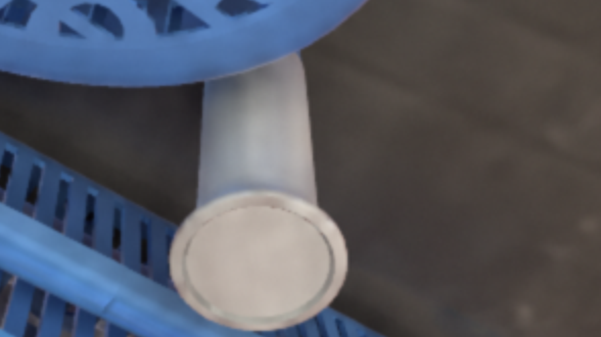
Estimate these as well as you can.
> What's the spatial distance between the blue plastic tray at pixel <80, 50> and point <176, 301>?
Somewhere around 67 millimeters.
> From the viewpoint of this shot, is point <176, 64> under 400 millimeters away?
yes
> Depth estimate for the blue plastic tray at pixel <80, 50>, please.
203 millimeters.
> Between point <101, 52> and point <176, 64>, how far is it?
roughly 14 millimeters
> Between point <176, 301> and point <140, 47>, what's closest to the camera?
It's point <140, 47>.
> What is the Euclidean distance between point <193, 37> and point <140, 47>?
roughly 10 millimeters
